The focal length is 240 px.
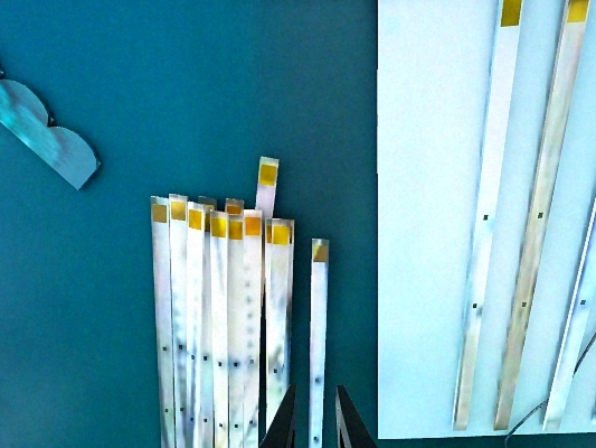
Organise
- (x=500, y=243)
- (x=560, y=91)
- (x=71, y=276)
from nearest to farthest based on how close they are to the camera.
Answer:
(x=560, y=91)
(x=500, y=243)
(x=71, y=276)

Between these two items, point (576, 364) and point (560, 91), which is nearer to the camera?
point (560, 91)

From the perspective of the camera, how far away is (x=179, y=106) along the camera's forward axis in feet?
0.384

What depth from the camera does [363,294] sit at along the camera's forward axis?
0.447ft

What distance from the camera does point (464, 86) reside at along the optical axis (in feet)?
0.337

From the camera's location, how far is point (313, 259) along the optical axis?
0.130 metres

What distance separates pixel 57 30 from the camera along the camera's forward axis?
0.369ft

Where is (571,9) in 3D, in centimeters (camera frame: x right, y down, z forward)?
(10.9, -8.5, 9.0)

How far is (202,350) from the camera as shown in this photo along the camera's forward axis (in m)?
0.148

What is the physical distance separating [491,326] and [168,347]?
19.1 centimetres

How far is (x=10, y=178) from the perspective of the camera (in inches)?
5.22

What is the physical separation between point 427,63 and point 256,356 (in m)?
0.175

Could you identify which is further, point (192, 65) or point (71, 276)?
point (71, 276)

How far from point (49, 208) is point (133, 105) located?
0.240 ft

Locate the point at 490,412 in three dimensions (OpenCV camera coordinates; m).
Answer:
(0.125, 0.122, 0.150)

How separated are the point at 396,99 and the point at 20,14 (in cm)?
16.7

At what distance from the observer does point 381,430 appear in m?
0.159
